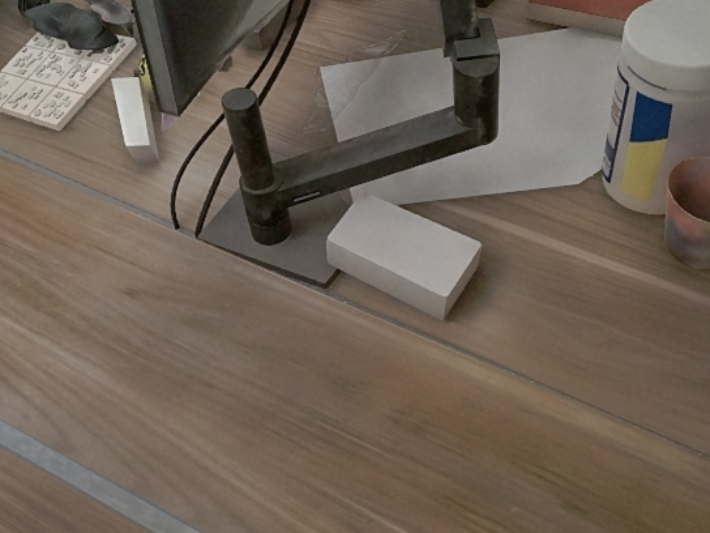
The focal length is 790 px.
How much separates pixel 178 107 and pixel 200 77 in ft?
0.13

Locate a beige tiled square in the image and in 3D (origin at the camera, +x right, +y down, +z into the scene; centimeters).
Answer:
(43, 94), at (-42.0, -23.2, 108.3)

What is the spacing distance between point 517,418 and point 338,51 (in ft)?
2.02

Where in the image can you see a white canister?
[663, 93]

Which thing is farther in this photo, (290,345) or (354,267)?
(354,267)

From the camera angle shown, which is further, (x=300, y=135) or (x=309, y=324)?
(x=300, y=135)

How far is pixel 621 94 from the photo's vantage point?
776 mm

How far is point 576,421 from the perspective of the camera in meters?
0.69

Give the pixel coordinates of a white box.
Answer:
(445, 265)

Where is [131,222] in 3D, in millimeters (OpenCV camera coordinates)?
(-245, -48, 880)

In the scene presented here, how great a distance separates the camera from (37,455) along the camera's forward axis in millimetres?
722

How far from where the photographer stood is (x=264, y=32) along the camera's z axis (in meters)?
1.10

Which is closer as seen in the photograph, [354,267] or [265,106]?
[354,267]

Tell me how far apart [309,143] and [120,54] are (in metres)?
0.34

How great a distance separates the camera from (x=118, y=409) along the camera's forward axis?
0.74 metres

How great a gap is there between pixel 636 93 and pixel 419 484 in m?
0.42

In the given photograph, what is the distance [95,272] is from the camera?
0.84m

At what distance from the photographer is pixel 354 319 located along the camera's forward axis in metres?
0.77

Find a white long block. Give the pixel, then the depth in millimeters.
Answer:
(129, 90), 1038 millimeters

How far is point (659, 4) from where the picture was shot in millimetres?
755

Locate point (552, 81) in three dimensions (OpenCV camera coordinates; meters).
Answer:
(0.258, -0.241, 1.015)
